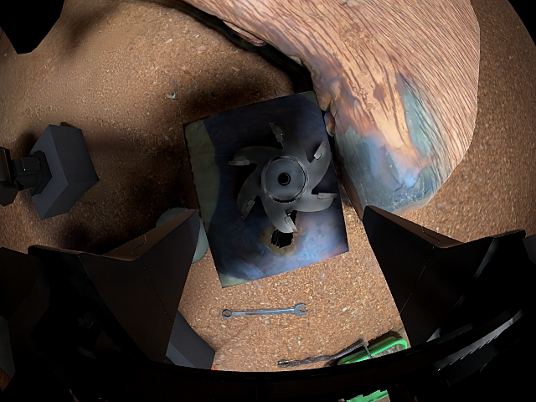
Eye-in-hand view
In this image, the point at (295, 95) sits on the gripper's right.
The sideways and vertical offset from the gripper's axis to the point at (247, 49) is 0.038 meters left and 0.153 meters up.
Taken left-right from the claw, the point at (267, 118) is located 0.007 meters left.
